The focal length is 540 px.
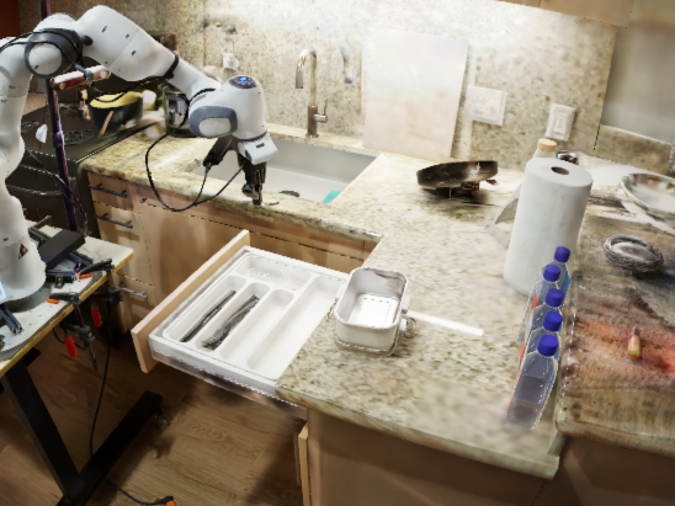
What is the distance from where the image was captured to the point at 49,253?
4.496 ft

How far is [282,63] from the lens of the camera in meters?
1.915

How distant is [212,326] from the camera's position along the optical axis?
1.174 m

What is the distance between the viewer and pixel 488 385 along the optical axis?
92.5 centimetres

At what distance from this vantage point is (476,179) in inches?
57.27

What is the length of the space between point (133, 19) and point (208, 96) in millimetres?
1291

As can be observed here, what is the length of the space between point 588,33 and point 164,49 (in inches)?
47.48

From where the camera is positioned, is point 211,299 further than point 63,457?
No

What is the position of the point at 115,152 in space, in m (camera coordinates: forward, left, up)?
(1.809, 0.799, 0.358)

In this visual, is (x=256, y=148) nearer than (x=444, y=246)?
Yes

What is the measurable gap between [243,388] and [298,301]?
0.284 m

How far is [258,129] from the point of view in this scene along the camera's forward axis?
47.68 inches

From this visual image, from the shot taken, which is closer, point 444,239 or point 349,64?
point 444,239

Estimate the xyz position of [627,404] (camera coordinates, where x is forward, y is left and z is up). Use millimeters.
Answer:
(724, -441, -234)

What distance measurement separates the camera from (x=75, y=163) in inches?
67.82

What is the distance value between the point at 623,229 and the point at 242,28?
150.6 cm

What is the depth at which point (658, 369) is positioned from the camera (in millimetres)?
784
